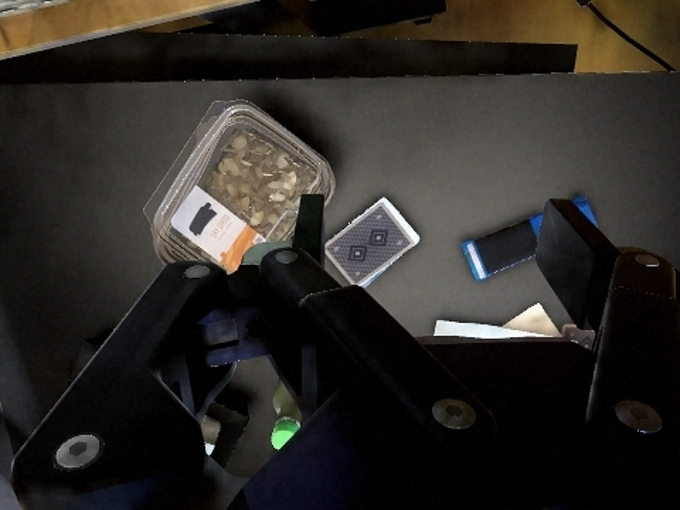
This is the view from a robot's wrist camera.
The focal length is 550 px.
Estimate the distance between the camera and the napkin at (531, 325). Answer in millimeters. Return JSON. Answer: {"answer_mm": 652}
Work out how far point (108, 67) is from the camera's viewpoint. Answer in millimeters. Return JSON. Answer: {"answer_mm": 894}
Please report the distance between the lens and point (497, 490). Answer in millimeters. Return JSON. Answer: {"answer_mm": 71}
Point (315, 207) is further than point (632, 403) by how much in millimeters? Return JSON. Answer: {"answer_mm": 75}
